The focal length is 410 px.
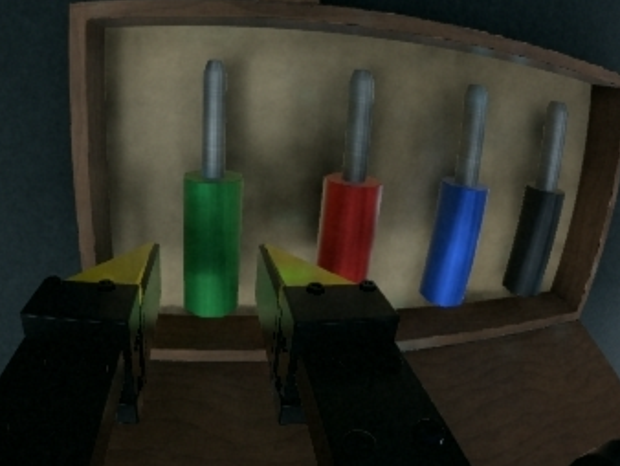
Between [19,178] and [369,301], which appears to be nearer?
[369,301]

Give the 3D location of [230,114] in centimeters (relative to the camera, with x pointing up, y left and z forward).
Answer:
(3.7, 2.5, 12.4)

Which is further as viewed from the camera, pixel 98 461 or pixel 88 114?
pixel 88 114

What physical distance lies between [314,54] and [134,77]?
0.191 ft

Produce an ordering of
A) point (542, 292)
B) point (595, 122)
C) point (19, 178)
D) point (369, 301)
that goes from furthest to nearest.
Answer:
point (542, 292)
point (595, 122)
point (19, 178)
point (369, 301)

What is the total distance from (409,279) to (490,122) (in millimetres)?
70

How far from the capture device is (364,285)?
8.5cm

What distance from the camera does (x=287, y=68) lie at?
12.3cm

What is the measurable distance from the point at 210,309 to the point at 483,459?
105 mm

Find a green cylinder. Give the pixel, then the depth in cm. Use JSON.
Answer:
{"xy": [222, 213], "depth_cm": 11.7}

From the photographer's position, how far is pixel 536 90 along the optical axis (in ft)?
0.489

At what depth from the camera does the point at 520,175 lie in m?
0.161

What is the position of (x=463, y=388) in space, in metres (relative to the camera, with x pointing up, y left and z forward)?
(-0.056, -0.058, 0.137)

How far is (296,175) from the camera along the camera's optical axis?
0.448 ft

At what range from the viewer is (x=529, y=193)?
0.155 metres

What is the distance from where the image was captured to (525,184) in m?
0.163

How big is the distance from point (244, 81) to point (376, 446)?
0.107 meters

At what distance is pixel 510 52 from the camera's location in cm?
11.7
